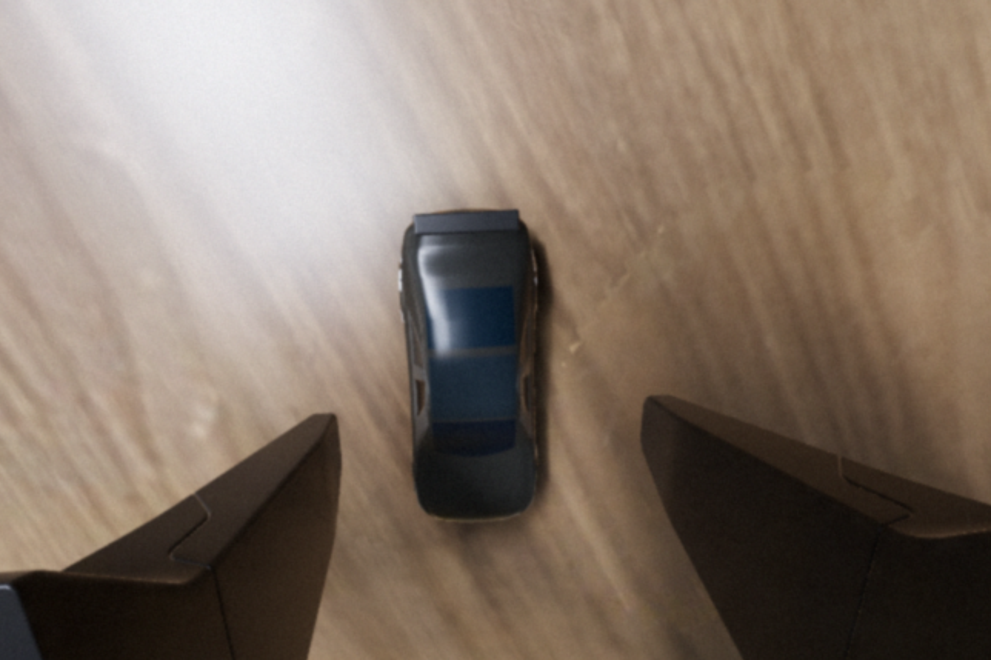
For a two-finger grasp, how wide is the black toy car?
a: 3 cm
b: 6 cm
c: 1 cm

a

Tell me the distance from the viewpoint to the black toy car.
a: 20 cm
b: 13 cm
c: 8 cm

b

